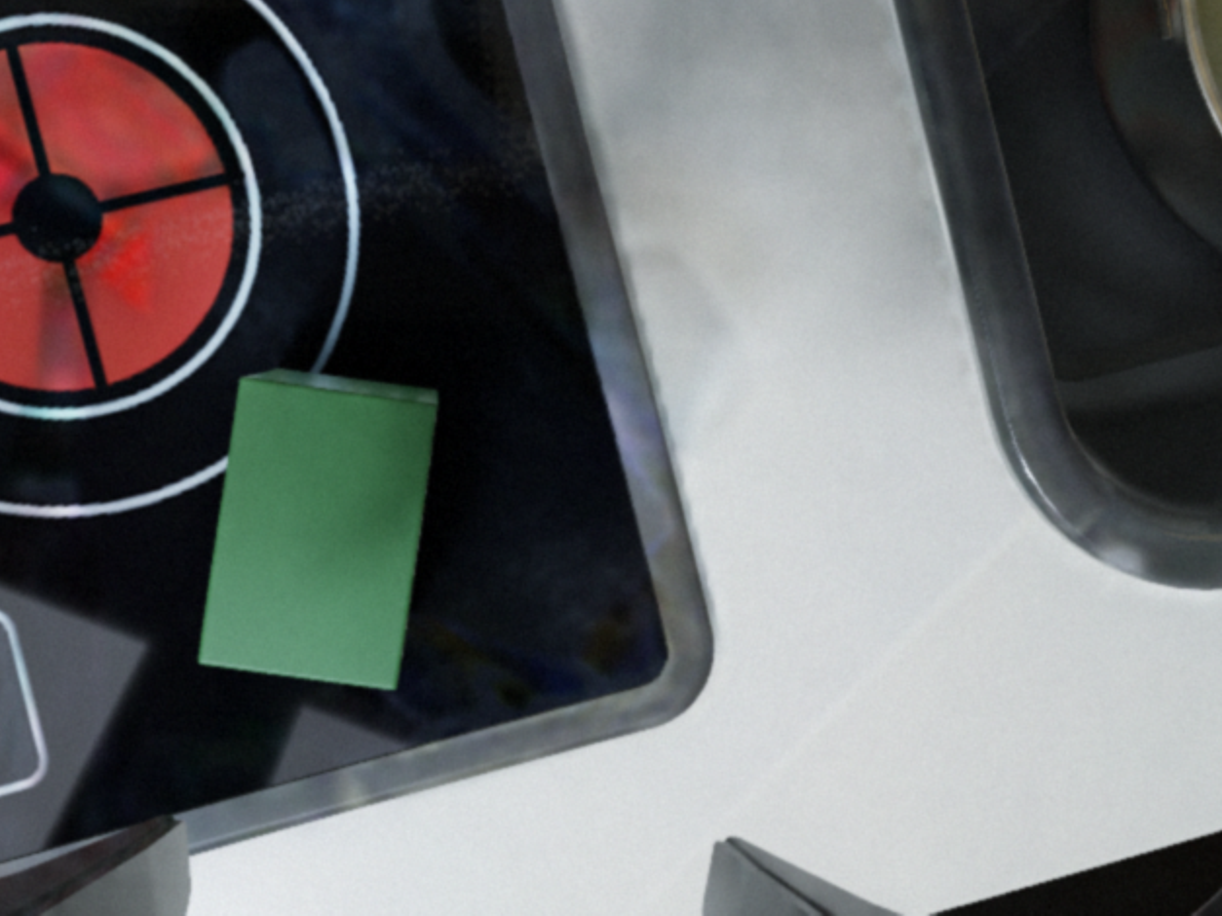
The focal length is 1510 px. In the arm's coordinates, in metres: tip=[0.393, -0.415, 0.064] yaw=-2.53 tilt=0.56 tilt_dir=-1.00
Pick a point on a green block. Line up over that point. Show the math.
Green block: pixel (349, 457)
Where the gripper would land: (445, 687)
Gap right in the picture ≈ -0.015 m
Gap up in the picture ≈ 0.038 m
Picture right, in the arm's axes = (cos(yaw), sin(yaw)) = (cos(-2.53), sin(-2.53)) = (-0.819, -0.574)
Picture up, in the arm's axes = (-sin(yaw), cos(yaw)) = (0.574, -0.819)
Move = gap right × picture right + gap up × picture up = -0.015 × (-0.819, -0.574) + 0.038 × (0.574, -0.819) = (0.034, -0.023) m
Target = tip + move = (0.393, -0.415) + (0.034, -0.023) = (0.427, -0.438) m
Length of the move = √(0.034² + (-0.023)²) = 0.041 m
Lined up before moving (within 0.02 m)? 0.041 ≥ 0.02, so no
